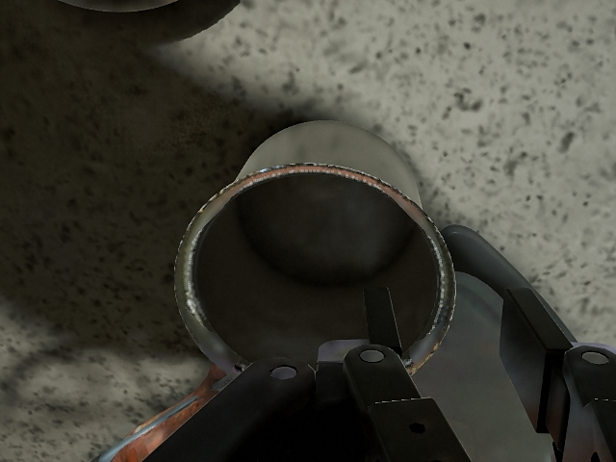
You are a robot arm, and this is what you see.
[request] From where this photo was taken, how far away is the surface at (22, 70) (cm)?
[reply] From where the picture was taken, the surface at (22, 70) is about 28 cm away.
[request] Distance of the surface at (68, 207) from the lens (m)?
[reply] The distance between the lens and the surface at (68, 207) is 0.31 m.
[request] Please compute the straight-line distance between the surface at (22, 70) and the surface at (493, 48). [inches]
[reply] Measured in 3D, the distance from the surface at (22, 70) to the surface at (493, 48) is 8 in.
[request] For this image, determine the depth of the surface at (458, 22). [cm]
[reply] Measured from the camera, the surface at (458, 22) is 25 cm away.
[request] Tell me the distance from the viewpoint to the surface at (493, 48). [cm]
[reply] The estimated depth of the surface at (493, 48) from the camera is 25 cm.
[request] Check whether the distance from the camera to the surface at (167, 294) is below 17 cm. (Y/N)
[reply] N
